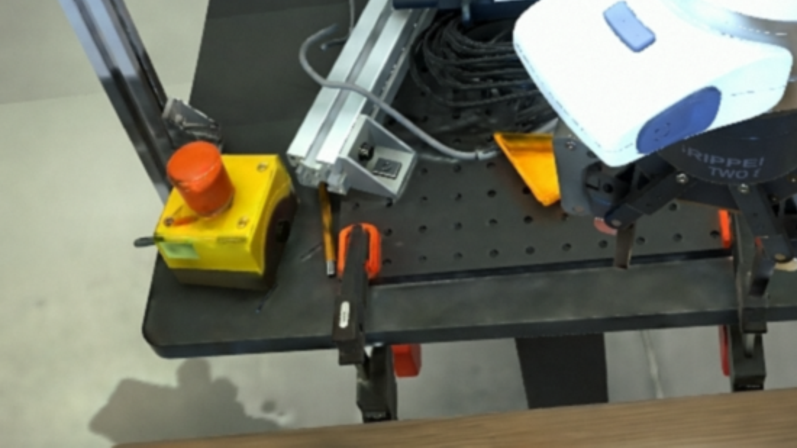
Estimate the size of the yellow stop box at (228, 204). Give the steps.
Actual size ~ 9.6 cm
Edges: (214, 285), (238, 155)
Size in pixels = sqrt((238 - 214)**2 + (285 - 155)**2) = 132 px
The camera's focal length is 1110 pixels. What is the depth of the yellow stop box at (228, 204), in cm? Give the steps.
Distance from the camera = focal length * actual size / size in pixels = 1110 * 9.6 / 132 = 80.7 cm
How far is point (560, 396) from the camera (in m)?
1.010
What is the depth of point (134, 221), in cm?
176.7
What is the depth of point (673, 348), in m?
1.504
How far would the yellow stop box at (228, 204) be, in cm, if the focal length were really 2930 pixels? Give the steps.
Distance from the camera = focal length * actual size / size in pixels = 2930 * 9.6 / 132 = 213.1 cm
